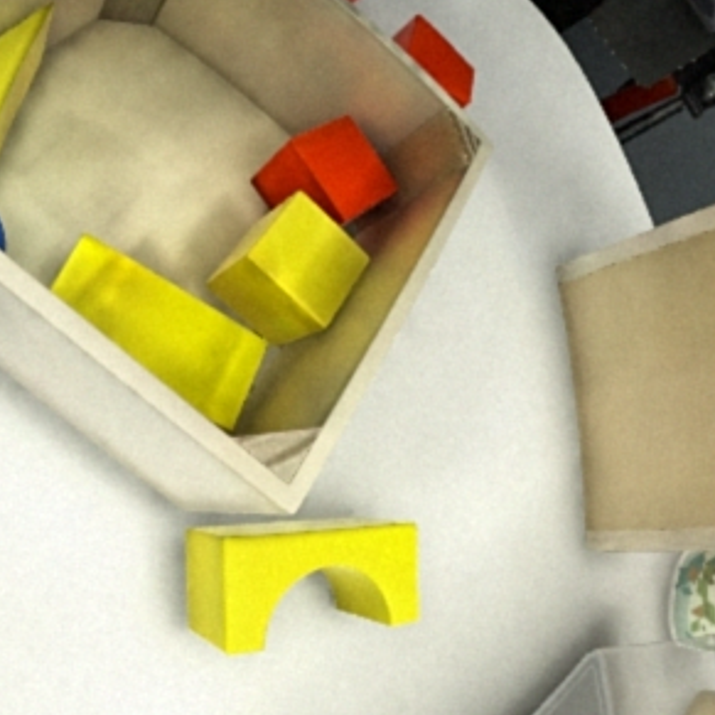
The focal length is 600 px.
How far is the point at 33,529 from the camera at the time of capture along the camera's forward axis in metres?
0.13

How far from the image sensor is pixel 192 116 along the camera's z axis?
0.18 metres

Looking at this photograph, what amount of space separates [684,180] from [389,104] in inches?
52.90

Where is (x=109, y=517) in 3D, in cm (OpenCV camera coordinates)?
(-6.6, 4.3, 14.6)

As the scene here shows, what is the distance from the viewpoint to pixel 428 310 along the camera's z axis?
0.762 feet

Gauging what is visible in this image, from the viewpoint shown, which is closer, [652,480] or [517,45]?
[652,480]

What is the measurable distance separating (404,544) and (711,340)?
161mm

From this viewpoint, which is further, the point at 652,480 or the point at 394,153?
the point at 652,480

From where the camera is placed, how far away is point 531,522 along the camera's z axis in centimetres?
24.5

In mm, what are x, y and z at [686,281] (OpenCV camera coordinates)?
(144, -34, 234)

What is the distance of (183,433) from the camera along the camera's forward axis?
0.337ft

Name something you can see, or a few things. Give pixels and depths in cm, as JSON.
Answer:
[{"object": "yellow cube", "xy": [293, 246], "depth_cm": 16.0}]

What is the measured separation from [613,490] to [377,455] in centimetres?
12.9

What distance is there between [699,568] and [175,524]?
312 mm

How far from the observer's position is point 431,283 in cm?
23.7

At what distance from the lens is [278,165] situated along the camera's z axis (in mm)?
179

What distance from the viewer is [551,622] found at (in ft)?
0.80

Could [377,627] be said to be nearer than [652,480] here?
Yes
